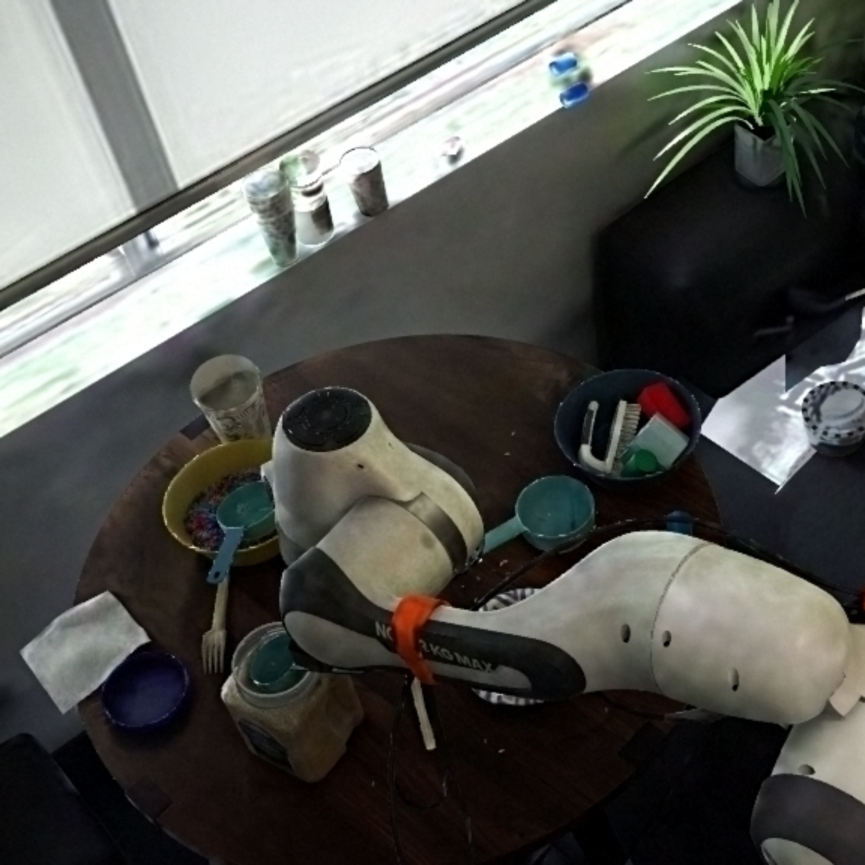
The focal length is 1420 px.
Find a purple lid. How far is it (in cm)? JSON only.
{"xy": [150, 696], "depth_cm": 157.1}
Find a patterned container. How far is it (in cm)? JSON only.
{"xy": [823, 412], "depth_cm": 267.2}
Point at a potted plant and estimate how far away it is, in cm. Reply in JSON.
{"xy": [756, 161], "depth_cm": 273.4}
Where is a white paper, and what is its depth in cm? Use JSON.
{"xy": [69, 643], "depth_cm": 162.2}
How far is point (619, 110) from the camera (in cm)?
264.6
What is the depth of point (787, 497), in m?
2.562
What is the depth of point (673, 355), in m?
2.749
